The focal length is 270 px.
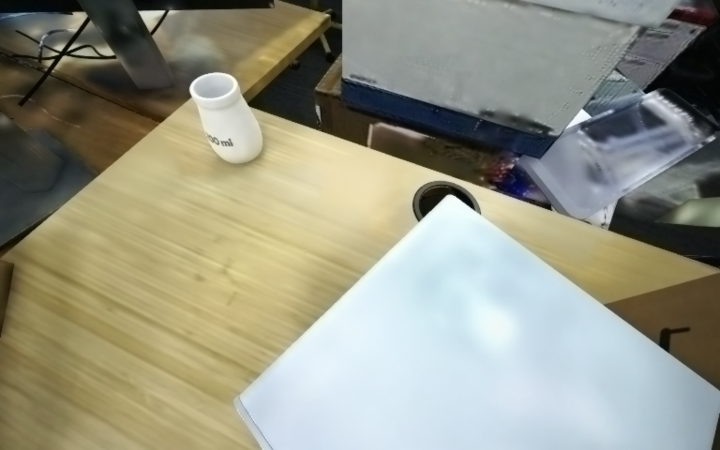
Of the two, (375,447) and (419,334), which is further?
(419,334)

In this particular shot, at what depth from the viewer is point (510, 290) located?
0.148m

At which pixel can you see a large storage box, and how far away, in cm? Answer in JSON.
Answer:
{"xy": [498, 85], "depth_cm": 51.9}

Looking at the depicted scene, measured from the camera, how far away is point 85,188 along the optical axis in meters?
0.357

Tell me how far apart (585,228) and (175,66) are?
32.07 inches

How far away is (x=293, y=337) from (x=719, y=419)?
11.20 inches

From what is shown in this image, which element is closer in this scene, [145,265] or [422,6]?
[145,265]

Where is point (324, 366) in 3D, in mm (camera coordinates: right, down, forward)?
(-16, 65, 125)

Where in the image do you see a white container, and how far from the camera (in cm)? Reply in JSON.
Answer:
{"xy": [222, 101], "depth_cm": 31.0}

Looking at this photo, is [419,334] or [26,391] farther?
[26,391]

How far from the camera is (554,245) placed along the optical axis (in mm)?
353

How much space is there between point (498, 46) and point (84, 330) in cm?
68.9

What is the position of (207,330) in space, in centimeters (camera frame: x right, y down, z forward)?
(-15.6, 10.8, 28.0)

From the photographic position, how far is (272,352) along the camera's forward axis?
0.273m

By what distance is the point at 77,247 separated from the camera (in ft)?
1.038

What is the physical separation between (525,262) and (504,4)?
0.473 meters

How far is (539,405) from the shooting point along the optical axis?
0.122m

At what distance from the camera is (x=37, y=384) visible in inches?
9.84

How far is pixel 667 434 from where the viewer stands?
0.119m
